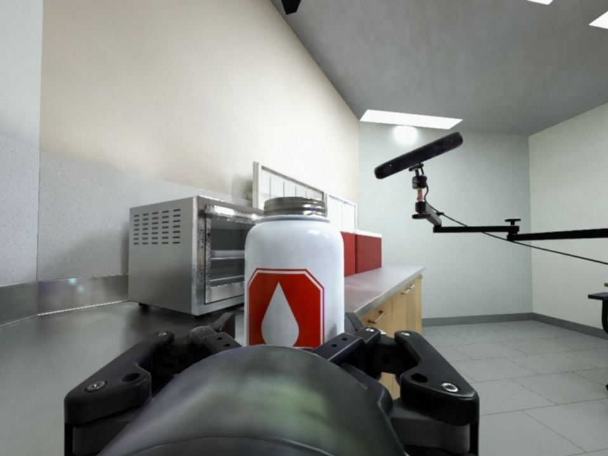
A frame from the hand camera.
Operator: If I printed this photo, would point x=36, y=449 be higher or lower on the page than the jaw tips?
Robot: lower
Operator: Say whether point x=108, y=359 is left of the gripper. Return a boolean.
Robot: true
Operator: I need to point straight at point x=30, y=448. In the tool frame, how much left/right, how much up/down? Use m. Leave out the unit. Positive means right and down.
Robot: -0.248, 0.129
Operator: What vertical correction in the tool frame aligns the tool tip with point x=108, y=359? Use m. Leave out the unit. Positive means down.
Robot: 0.132
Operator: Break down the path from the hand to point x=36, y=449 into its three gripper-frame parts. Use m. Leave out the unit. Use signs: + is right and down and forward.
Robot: -0.241, 0.129, 0.024
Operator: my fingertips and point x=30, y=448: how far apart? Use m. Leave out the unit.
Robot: 0.280
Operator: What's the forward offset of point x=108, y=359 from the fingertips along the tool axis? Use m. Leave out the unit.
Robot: 0.197
